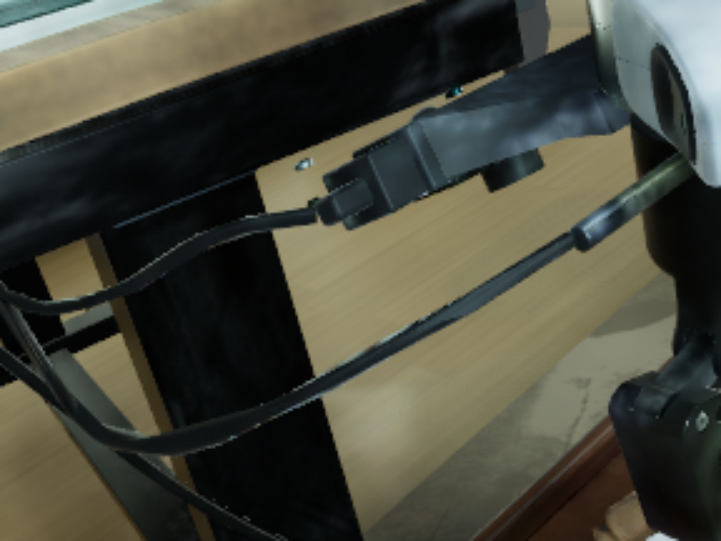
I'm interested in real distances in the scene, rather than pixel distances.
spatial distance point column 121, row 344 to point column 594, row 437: 144 centimeters.
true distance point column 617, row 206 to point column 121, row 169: 36 centimeters.
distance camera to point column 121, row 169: 55 centimeters.
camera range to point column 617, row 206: 25 centimeters.
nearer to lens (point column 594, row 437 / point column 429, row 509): Point column 594, row 437.
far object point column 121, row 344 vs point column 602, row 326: Point column 121, row 344.
